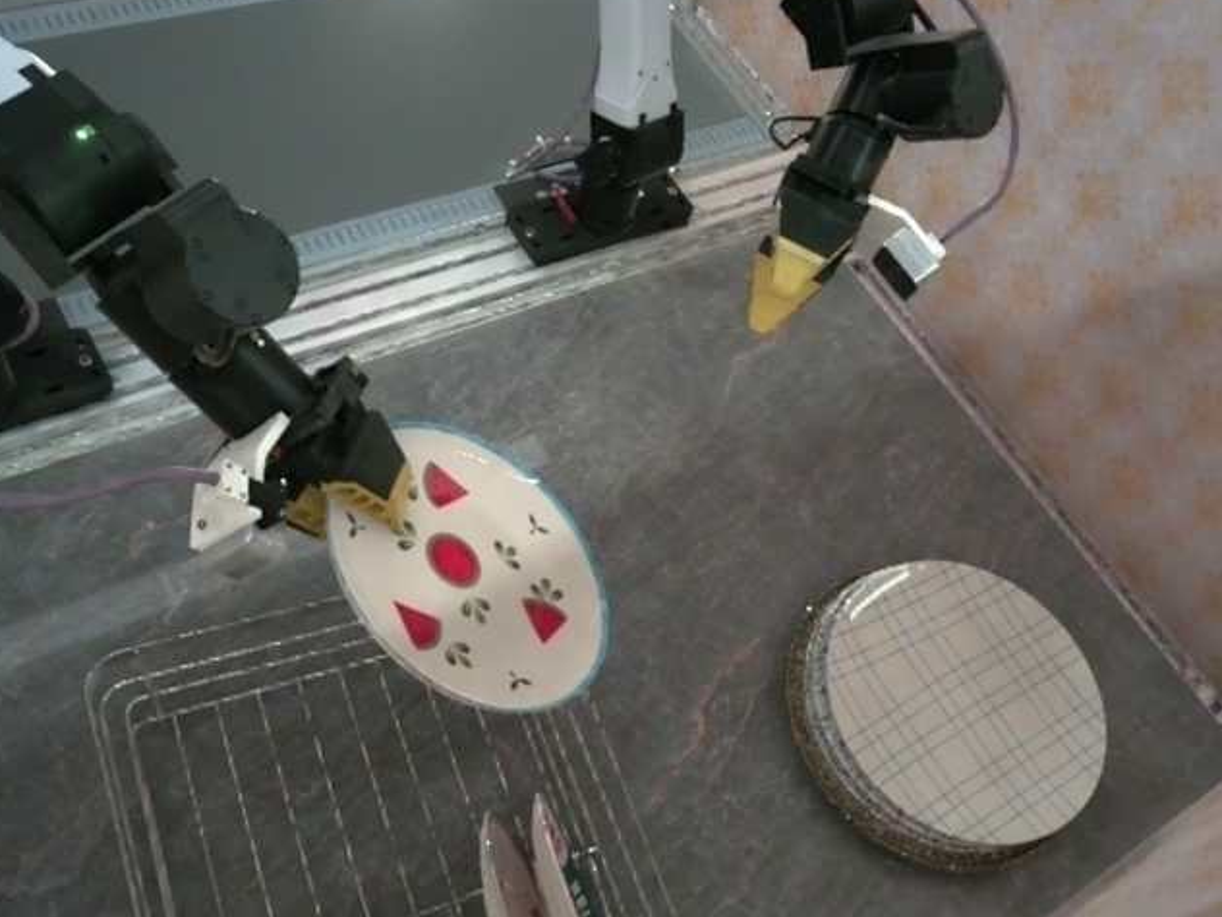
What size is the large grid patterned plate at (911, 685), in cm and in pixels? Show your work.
Actual span ≈ 25.3 cm
Edges: (854, 591), (1076, 813)
Span in pixels = sqrt((1076 - 854)^2 + (813 - 591)^2) = 314 px
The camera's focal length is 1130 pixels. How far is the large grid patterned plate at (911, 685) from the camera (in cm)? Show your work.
Depth = focal length * actual span / span in pixels = 1130 * 25.3 / 314 = 91.0 cm
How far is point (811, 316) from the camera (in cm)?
119.3
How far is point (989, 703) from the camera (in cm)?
96.6
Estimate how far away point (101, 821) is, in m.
0.790
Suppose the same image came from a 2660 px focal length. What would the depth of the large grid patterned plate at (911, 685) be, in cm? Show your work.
Depth = focal length * actual span / span in pixels = 2660 * 25.3 / 314 = 214.3 cm
